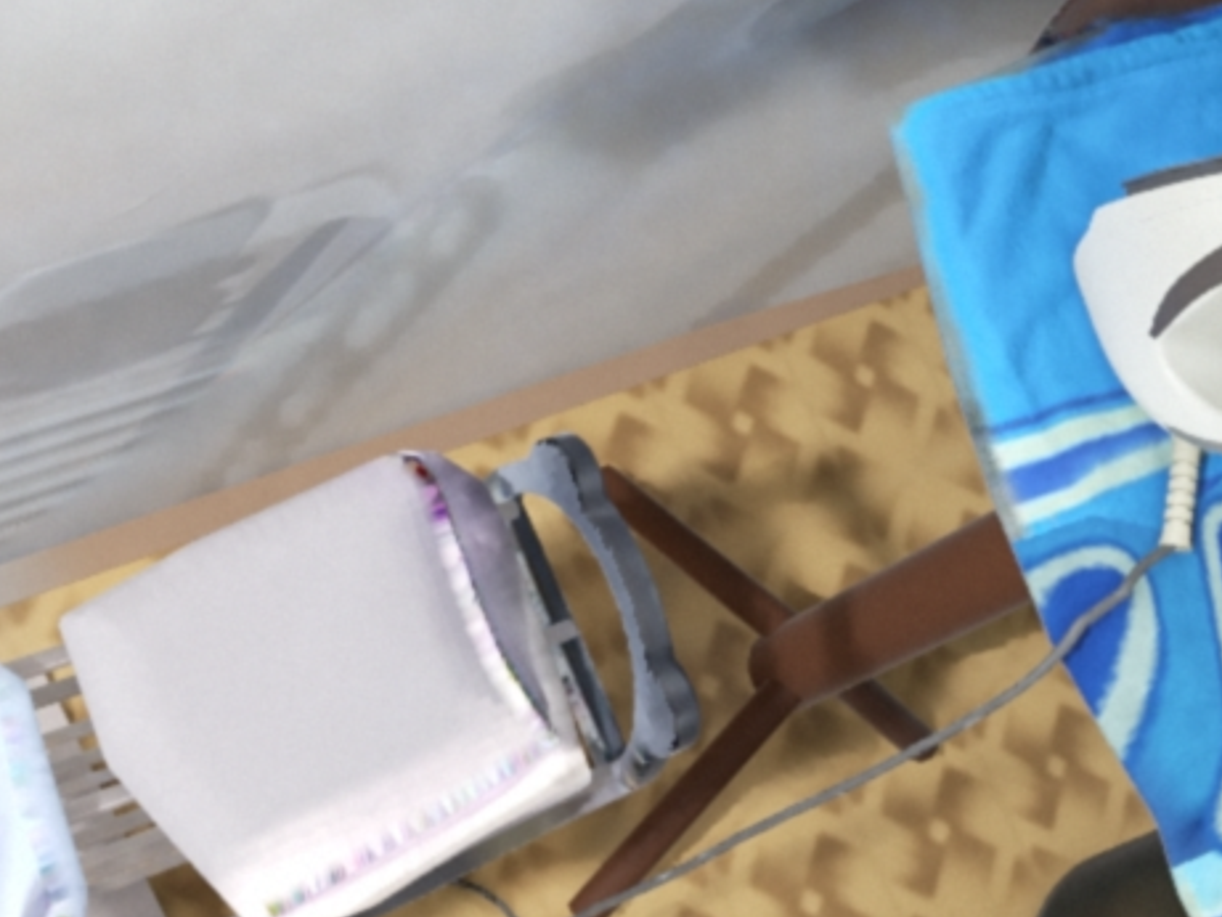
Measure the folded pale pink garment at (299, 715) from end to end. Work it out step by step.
Physical size ≈ 22.5 cm
Edges: (130, 792), (535, 609)
Apparent size = √((535 - 130)² + (792 - 609)²) = 444 px
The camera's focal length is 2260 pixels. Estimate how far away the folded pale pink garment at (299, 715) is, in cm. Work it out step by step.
Depth = focal length · physical size / apparent size = 2260 · 22.5 / 444 = 114.5 cm
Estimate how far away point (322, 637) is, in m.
1.109
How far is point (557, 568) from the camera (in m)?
1.952
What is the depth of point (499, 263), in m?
1.528
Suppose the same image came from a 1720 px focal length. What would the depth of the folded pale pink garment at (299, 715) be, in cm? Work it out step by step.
Depth = focal length · physical size / apparent size = 1720 · 22.5 / 444 = 87.2 cm
